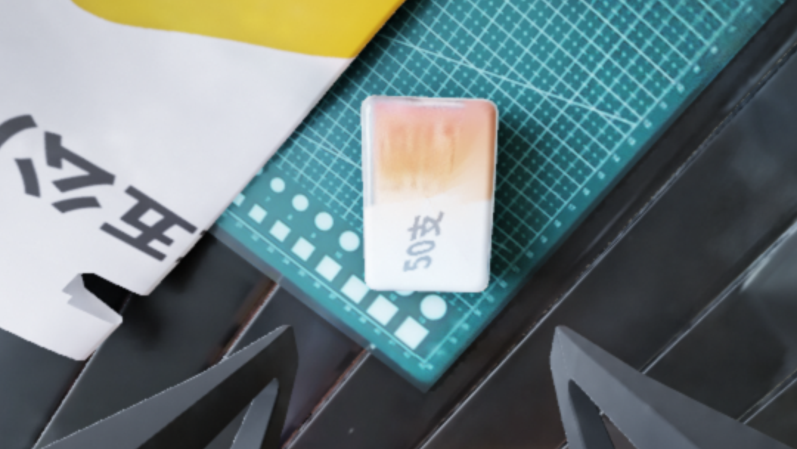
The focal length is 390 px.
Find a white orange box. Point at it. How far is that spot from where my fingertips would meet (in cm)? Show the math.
Where the fingertips would meet: pixel (424, 344), depth ~ 11.6 cm
White orange box: pixel (433, 240), depth ~ 15.9 cm
Forward = object depth - fingertip depth = 15.9 - 11.6 = 4.3 cm
Right of the fingertips ~ 0.3 cm
Down from the fingertips ~ -2.9 cm
Total distance = sqrt(forward**2 + right**2 + down**2) = sqrt(4.3**2 + 0.3**2 + (-2.9)**2) = 5.2 cm
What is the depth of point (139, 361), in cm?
21.7
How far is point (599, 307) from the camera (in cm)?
19.5
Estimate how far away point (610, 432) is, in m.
0.209
